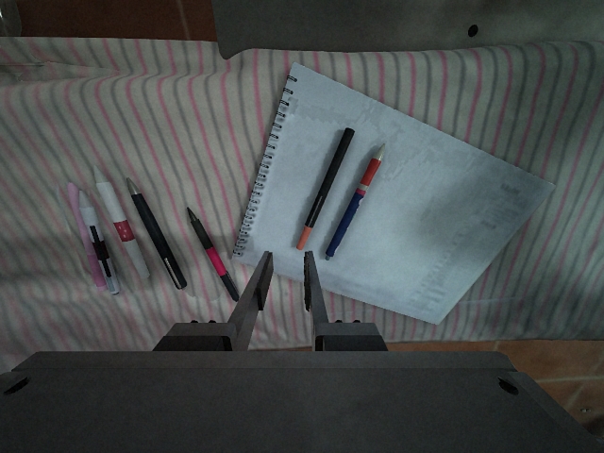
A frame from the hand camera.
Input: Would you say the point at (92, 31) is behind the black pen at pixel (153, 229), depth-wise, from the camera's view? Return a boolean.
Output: true
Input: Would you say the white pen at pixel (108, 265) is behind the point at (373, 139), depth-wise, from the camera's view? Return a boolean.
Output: true
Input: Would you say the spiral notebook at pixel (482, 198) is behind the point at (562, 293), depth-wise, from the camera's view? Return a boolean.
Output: false
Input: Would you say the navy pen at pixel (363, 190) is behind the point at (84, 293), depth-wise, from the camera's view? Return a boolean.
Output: false
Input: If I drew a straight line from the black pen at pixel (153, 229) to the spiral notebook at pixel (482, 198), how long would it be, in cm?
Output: about 36.9 centimeters
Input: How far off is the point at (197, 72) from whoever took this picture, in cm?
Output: about 19.1 centimeters
